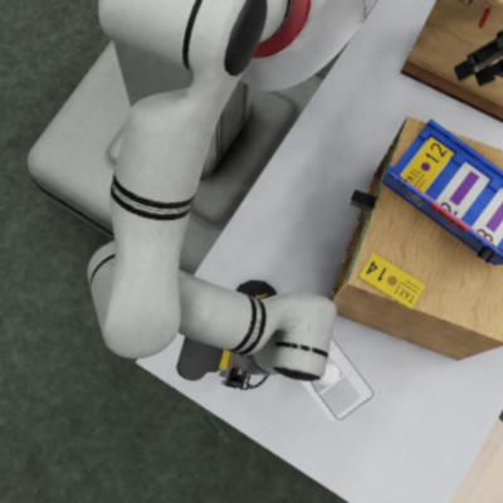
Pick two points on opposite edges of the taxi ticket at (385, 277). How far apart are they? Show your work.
Physical span ~ 7.6 cm
Edge pixels: (366, 265), (418, 297)
Span in pixels = sqrt((418 - 366)**2 + (297 - 265)**2) = 61 px
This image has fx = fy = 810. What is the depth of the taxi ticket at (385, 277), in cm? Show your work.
Distance = focal length * physical span / span in pixels = 810 * 7.6 / 61 = 100.9 cm
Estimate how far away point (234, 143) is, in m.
1.57
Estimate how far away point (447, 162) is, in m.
1.04
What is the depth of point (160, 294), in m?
0.68
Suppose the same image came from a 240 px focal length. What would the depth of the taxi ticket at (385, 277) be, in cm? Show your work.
Distance = focal length * physical span / span in pixels = 240 * 7.6 / 61 = 29.9 cm
